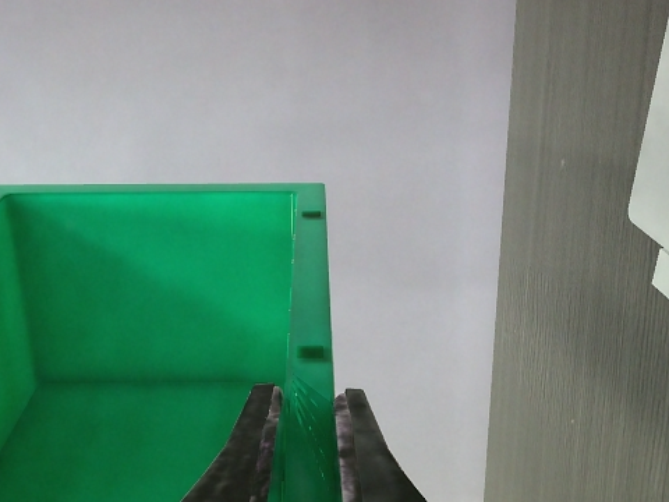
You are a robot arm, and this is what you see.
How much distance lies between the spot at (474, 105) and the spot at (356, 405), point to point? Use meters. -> Approx. 0.388 m.
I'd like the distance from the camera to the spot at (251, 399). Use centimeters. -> Approx. 16.2 cm.
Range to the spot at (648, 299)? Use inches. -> Approx. 14.3 in.
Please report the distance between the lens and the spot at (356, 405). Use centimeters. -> Approx. 16.3 cm.
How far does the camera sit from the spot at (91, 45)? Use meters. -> Approx. 0.464 m.
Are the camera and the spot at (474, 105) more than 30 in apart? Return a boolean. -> False
